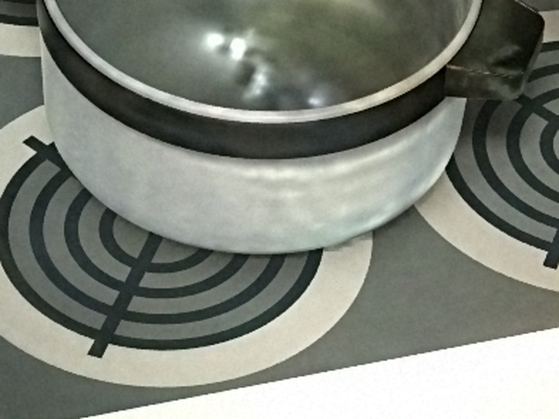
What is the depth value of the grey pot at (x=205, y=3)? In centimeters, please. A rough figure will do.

115 cm

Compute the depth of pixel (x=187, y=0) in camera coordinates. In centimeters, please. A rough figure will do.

115 cm

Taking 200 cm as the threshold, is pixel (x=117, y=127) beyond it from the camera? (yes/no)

no

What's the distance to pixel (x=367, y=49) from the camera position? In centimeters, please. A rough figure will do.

114 cm

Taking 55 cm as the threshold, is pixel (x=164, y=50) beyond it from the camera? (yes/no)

yes

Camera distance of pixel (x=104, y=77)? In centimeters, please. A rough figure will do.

104 cm

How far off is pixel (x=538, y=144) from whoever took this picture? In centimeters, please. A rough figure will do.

112 cm

